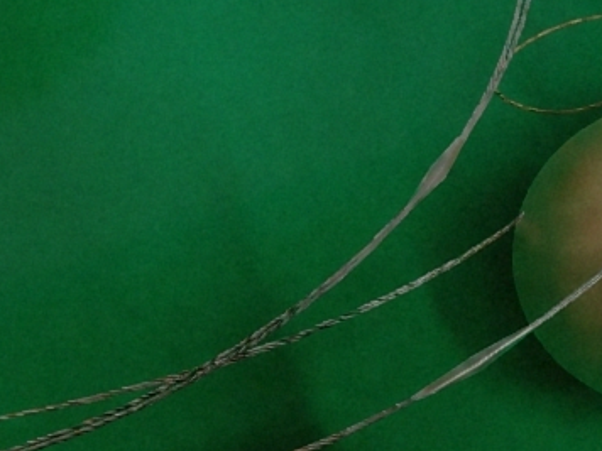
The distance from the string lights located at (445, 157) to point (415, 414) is four centimetres.
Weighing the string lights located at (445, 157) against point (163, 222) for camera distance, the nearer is the string lights located at (445, 157).
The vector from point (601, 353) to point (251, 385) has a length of four centimetres.
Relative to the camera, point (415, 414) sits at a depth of eleven centimetres.
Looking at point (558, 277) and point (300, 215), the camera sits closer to point (558, 277).
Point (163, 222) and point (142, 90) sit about two centimetres from each other.
